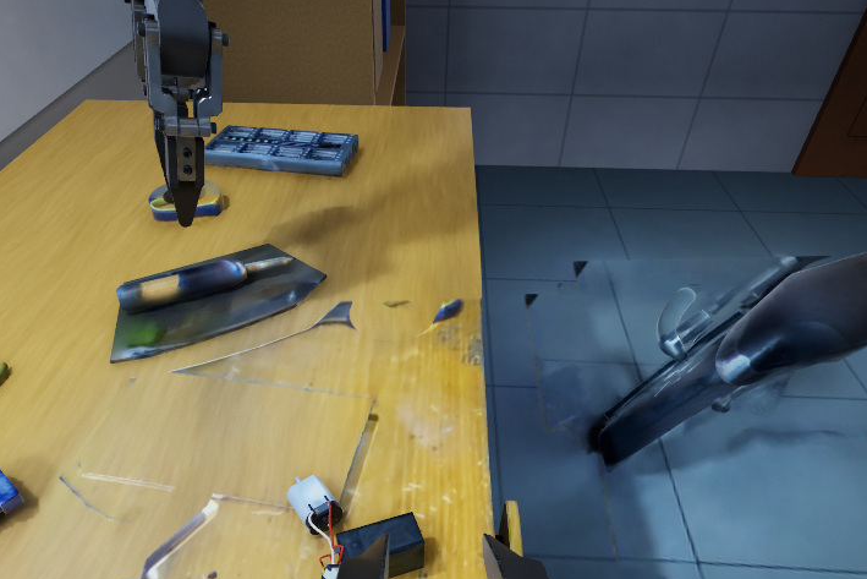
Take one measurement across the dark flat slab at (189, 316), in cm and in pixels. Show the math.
Real span: about 15.4 cm
Edge pixels: (113, 337), (322, 281)
Apparent span = sqrt((322 - 113)^2 + (337 - 281)^2) = 216 px
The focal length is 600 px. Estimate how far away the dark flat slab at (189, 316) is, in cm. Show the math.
Depth = focal length * real span / apparent span = 600 * 15.4 / 216 = 42.8 cm
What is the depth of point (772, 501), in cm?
136.2
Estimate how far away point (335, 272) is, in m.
0.485
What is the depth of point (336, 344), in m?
0.421
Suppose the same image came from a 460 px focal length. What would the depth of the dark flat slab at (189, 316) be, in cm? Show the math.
Depth = focal length * real span / apparent span = 460 * 15.4 / 216 = 32.8 cm
